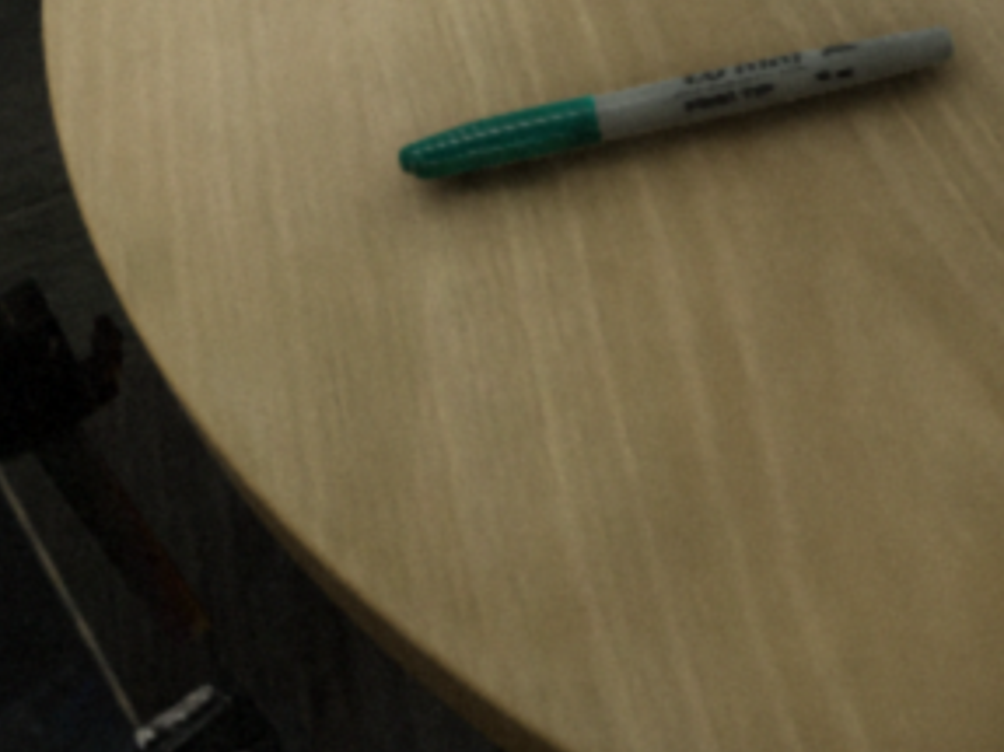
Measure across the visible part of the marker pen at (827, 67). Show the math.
Real span ≈ 8.5 cm
Opposite edges: (598, 119), (954, 39)
Span in pixels = sqrt((954 - 598)^2 + (119 - 39)^2) = 365 px
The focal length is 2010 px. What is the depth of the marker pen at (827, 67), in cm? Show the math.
Distance from the camera = focal length * real span / span in pixels = 2010 * 8.5 / 365 = 46.8 cm
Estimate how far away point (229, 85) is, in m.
0.567
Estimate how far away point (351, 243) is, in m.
0.510
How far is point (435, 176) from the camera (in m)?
0.505
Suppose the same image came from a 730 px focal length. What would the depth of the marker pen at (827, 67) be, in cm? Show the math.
Distance from the camera = focal length * real span / span in pixels = 730 * 8.5 / 365 = 17.0 cm
